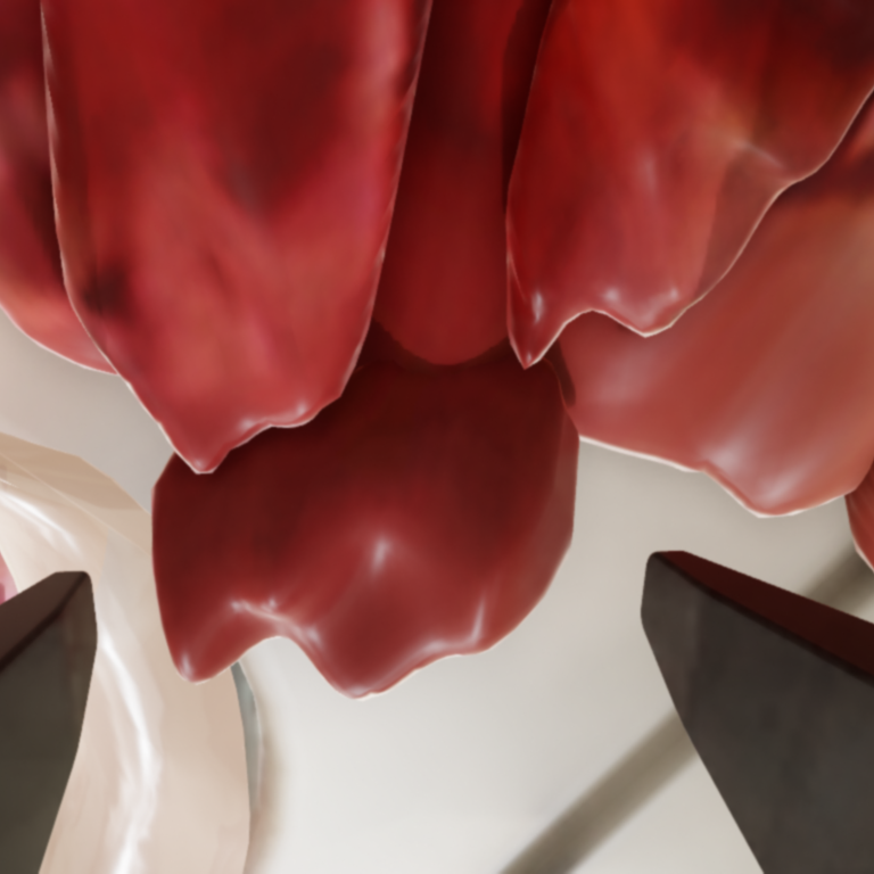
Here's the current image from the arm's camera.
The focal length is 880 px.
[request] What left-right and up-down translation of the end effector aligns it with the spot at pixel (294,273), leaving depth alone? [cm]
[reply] 0.9 left and 4.0 up
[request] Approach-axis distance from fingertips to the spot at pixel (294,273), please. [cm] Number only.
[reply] 0.9
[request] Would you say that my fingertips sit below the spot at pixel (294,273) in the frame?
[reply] yes
